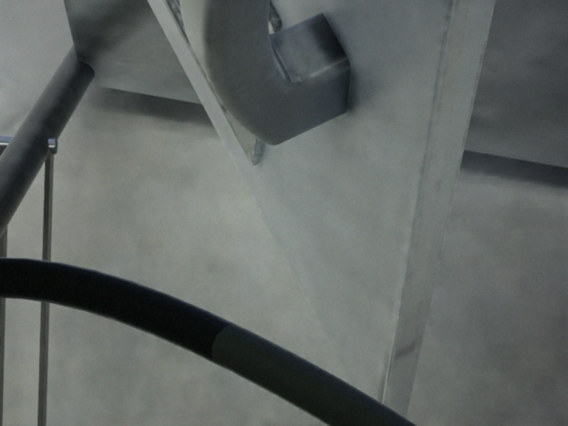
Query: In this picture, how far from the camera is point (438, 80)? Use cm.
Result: 35.4 cm
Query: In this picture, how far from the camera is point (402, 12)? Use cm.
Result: 35.5 cm
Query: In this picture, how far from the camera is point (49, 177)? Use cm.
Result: 84.8 cm
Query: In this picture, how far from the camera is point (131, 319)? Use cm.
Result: 26.6 cm
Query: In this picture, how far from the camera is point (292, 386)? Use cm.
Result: 24.9 cm
